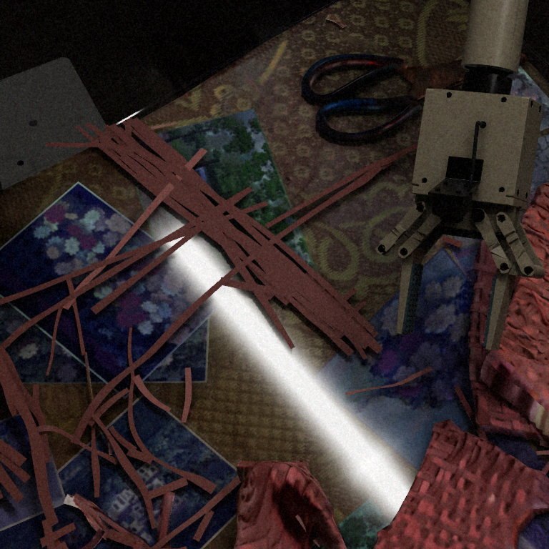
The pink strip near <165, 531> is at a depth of 1043 millimeters.
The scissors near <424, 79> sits 1269 millimeters from the camera.
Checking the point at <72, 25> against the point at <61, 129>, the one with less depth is the point at <61, 129>.
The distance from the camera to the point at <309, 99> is 1261 millimeters.
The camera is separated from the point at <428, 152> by 1003 millimeters.
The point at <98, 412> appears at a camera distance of 1086 millimeters.
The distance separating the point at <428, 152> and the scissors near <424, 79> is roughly 284 millimeters.
